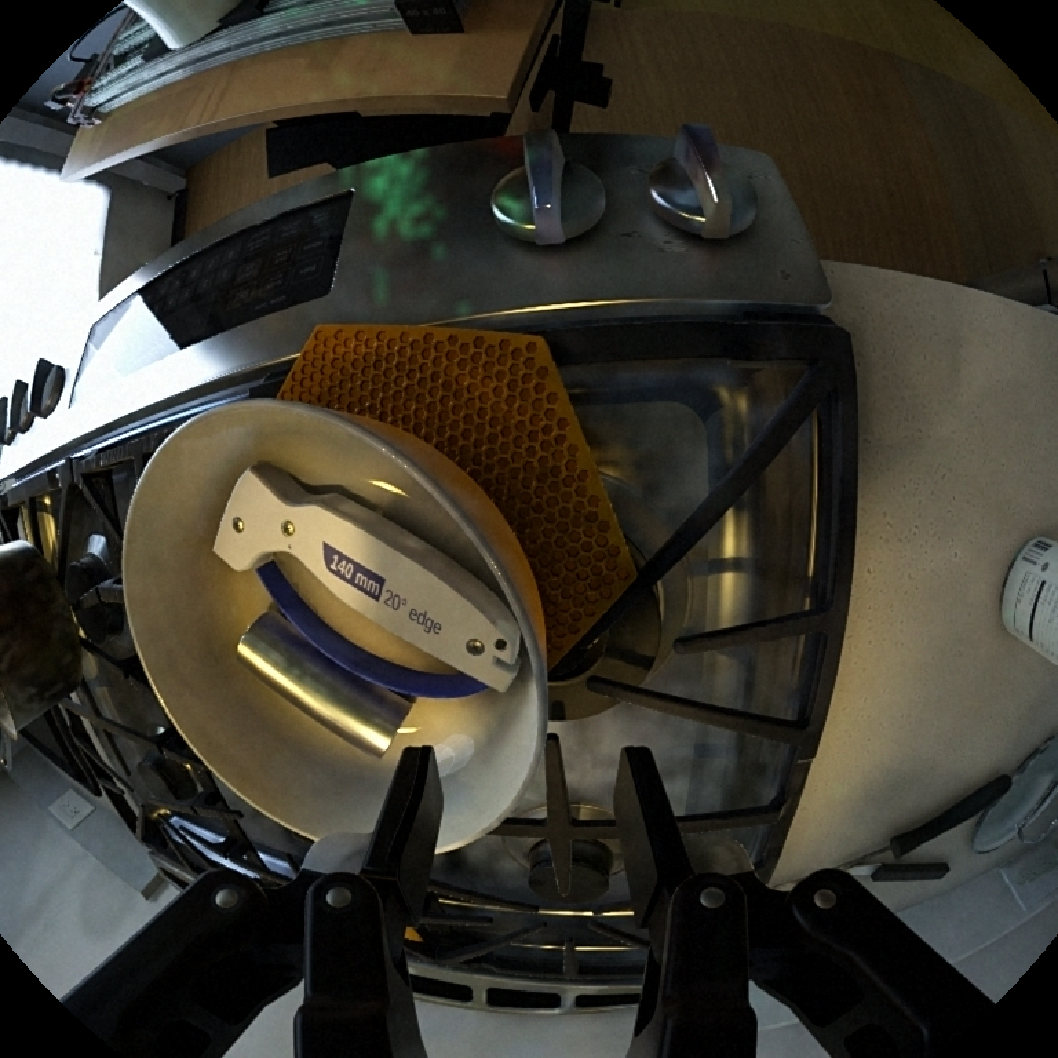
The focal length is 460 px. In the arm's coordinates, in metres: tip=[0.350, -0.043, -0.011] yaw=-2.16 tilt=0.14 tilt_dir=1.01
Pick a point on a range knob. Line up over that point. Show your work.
Range knob: at (707, 201)
Going straight down, the gripper lands at: (538, 720)
Gap right in the image ≈ 0.059 m
Gap up in the image ≈ 0.174 m
Image right, in the arm's axes = (cos(yaw), sin(yaw)) = (cos(-2.16), sin(-2.16)) = (-0.556, -0.831)
Image up, in the arm's axes = (-sin(yaw), cos(yaw)) = (0.831, -0.556)
Move = gap right × image right + gap up × image up = 0.059 × (-0.556, -0.831) + 0.174 × (0.831, -0.556) = (0.112, -0.146) m
New position = tip + move = (0.350, -0.043) + (0.112, -0.146) = (0.462, -0.189) m
Length of the move = √(0.112² + (-0.146)²) = 0.184 m
Lined up to begin with (within 0.02 m)? 0.184 ≥ 0.02, so no
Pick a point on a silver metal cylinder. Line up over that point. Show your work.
Silver metal cylinder: at (267, 641)
Going straight down, the gripper lands at: (538, 720)
Gap right in the image ≈ -0.121 m
Gap up in the image ≈ -0.008 m, ignoring height (the point only appears above the landing spot because of the viewpoint)
Image right, in the arm's axes = (cos(yaw), sin(yaw)) = (cos(-2.16), sin(-2.16)) = (-0.556, -0.831)
Image up, in the arm's axes = (-sin(yaw), cos(yaw)) = (0.831, -0.556)
Move = gap right × image right + gap up × image up = -0.121 × (-0.556, -0.831) + (-0.008) × (0.831, -0.556) = (0.061, 0.105) m
New position = tip + move = (0.350, -0.043) + (0.061, 0.105) = (0.411, 0.062) m
Length of the move = √(0.061² + 0.105²) = 0.121 m
Lined up to begin with (within 0.02 m)? 0.121 ≥ 0.02, so no
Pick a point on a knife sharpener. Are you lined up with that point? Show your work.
Knife sharpener: at (409, 575)
Going straight down, the gripper lands at: (538, 720)
Gap right in the image ≈ -0.051 m
Gap up in the image ≈ 0.025 m
Image right, in the arm's axes = (cos(yaw), sin(yaw)) = (cos(-2.16), sin(-2.16)) = (-0.556, -0.831)
Image up, in the arm's axes = (-sin(yaw), cos(yaw)) = (0.831, -0.556)
Move = gap right × image right + gap up × image up = -0.051 × (-0.556, -0.831) + 0.025 × (0.831, -0.556) = (0.049, 0.028) m
New position = tip + move = (0.350, -0.043) + (0.049, 0.028) = (0.399, -0.015) m
Length of the move = √(0.049² + 0.028²) = 0.056 m
Lined up (within 0.02 m)? 0.056 ≥ 0.02, so no
